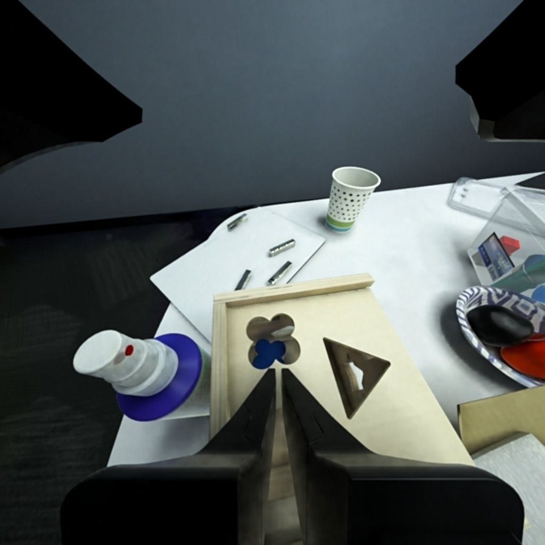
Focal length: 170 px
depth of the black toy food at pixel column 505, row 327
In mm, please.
The depth is 222 mm.
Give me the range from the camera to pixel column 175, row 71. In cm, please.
Estimated at 97.7 cm.
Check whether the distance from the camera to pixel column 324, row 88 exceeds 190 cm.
no
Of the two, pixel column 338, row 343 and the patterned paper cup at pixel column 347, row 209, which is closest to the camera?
Pixel column 338, row 343, I think.
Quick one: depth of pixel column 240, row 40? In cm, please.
Depth: 93.6 cm.
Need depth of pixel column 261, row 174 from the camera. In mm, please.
The depth is 1493 mm.
